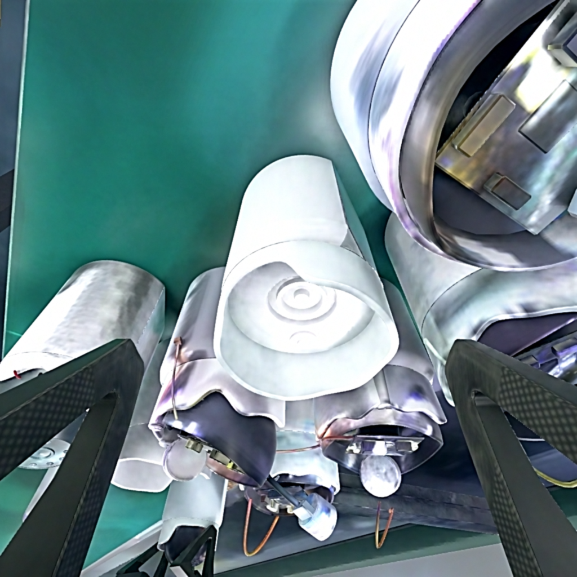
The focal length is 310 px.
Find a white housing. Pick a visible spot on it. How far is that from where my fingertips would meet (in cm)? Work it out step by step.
Where the fingertips would meet: at (293, 356), depth ≈ 9.4 cm
White housing: at (296, 284), depth ≈ 16.0 cm
Forward = object depth − fingertip depth = 16.0 − 9.4 = 6.6 cm
Right of the fingertips ≈ 0.2 cm
Down from the fingertips ≈ -2.2 cm
Straight-line distance = √(forward² + right² + down²) = √(6.6² + 0.2² + (-2.2)²) = 7.0 cm
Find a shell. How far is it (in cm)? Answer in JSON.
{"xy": [384, 440], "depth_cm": 18.4}
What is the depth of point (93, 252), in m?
0.25
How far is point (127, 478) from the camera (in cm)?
27.6
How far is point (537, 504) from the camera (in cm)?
6.9
